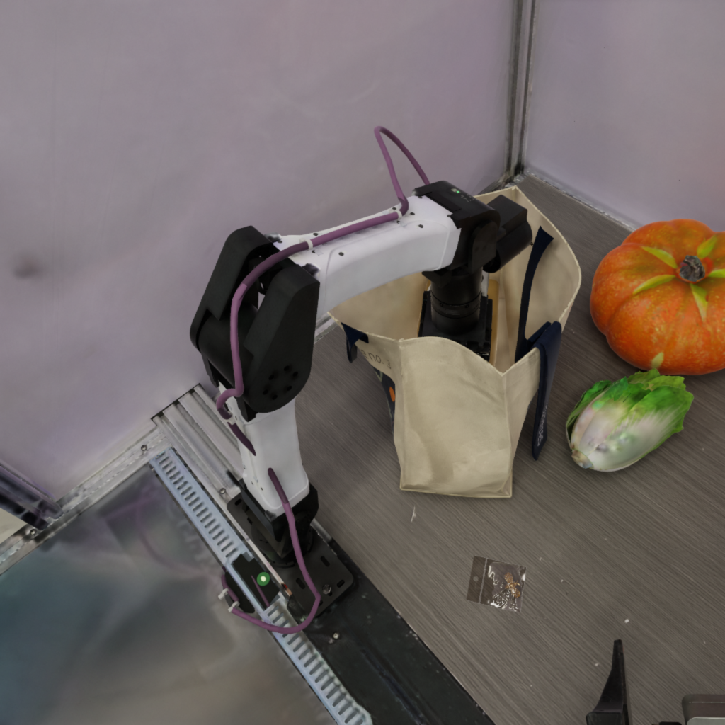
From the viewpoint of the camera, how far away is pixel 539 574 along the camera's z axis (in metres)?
0.766

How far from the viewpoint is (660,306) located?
803mm

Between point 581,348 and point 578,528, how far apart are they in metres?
0.279

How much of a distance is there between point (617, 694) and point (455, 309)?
0.397m

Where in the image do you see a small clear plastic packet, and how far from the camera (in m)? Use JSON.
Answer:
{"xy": [503, 591], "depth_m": 0.756}

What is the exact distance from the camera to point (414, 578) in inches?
30.91

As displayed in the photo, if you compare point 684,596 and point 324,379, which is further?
point 324,379

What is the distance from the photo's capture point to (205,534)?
86.0 centimetres

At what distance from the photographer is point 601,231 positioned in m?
1.055

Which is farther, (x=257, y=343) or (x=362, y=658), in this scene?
(x=362, y=658)

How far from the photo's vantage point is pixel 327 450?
0.902 m

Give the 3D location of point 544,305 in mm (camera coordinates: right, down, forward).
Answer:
(239, -75, 815)

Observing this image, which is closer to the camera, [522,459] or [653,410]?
[653,410]

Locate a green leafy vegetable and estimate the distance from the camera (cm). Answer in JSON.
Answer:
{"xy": [629, 434], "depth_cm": 75.8}

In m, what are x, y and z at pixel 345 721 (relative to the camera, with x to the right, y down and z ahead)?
(-0.020, 0.413, 0.713)

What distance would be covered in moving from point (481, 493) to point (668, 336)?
0.316 m

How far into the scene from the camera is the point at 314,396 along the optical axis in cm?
95.7

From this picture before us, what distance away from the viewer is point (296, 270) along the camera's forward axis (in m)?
0.470

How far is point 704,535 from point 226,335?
63.7 centimetres
